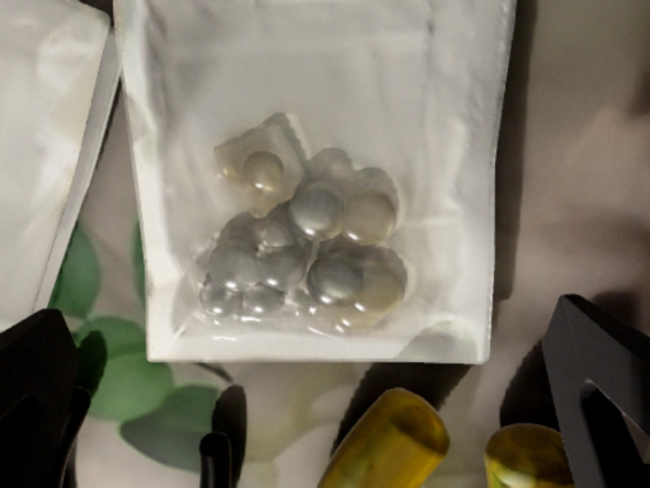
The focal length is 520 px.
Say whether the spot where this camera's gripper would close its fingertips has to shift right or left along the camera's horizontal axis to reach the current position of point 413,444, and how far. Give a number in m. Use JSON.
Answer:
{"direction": "right", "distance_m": 0.021}

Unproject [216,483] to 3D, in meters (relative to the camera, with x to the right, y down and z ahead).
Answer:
(-0.026, 0.057, 0.125)

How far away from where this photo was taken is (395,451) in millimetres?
110

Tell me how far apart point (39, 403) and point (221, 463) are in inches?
1.98

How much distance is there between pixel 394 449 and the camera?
0.110m

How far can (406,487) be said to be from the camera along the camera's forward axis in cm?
11.1

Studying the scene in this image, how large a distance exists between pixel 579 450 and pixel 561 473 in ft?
0.094

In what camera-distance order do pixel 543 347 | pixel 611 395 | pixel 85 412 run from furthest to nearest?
pixel 85 412 → pixel 543 347 → pixel 611 395

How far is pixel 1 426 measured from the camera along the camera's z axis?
0.086 m

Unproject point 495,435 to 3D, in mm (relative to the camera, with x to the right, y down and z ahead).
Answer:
(40, 45, 123)

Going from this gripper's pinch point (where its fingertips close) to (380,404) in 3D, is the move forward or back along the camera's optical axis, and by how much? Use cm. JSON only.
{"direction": "forward", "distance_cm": 1.9}

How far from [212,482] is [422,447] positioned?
0.052 metres

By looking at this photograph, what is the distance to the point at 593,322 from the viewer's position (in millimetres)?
81

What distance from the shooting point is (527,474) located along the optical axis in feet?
0.362

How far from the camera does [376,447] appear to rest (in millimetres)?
111

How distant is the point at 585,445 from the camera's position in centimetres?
8.4

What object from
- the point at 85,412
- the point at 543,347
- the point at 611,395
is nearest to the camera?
the point at 611,395

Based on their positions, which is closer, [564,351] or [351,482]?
[564,351]

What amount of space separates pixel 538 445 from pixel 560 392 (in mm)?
29

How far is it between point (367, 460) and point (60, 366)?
6.4 centimetres

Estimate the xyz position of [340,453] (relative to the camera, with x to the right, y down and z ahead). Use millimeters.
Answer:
(4, 47, 118)

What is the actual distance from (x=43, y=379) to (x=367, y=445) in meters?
0.065

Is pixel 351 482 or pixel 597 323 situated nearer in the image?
pixel 597 323

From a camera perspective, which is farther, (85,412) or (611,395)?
(85,412)

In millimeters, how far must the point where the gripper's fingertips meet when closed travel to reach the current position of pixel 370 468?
38

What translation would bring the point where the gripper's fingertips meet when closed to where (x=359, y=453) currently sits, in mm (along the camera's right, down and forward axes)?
(11, 30, 16)

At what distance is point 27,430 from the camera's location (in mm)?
86
